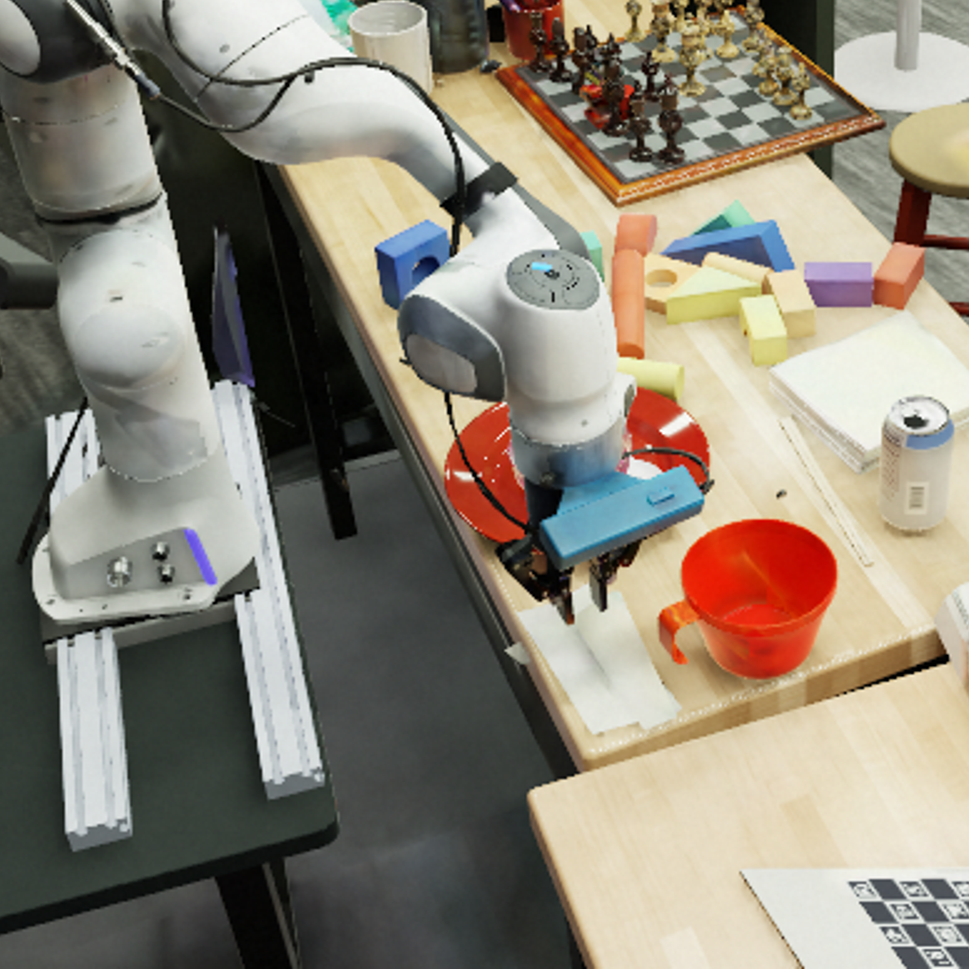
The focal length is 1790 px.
* **distance camera to the drink can:** 1.6 m
